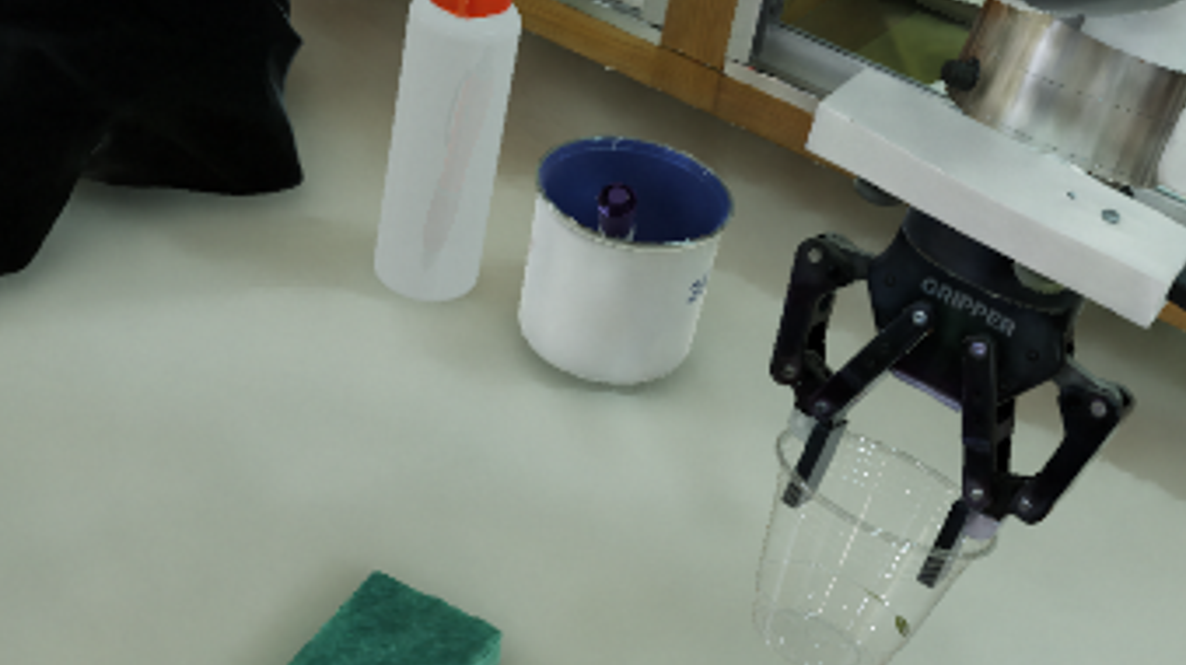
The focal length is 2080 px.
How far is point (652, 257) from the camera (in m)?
0.965
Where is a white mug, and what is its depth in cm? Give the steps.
Position in the image: (645, 316)
Endpoints: (612, 381), (640, 140)
Span in pixels = √((640 - 612)² + (381 - 140)²) = 243 px
Physical span ≈ 12.3 cm
Depth = focal length × physical span / span in pixels = 2080 × 12.3 / 243 = 105.3 cm
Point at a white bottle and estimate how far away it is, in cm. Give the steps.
Position in the image: (432, 173)
Endpoints: (391, 142), (496, 156)
Span in pixels = √((496 - 391)² + (156 - 142)²) = 106 px
Physical span ≈ 5.1 cm
Depth = focal length × physical span / span in pixels = 2080 × 5.1 / 106 = 100.1 cm
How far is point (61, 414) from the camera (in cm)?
91.8
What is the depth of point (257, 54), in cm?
110.0
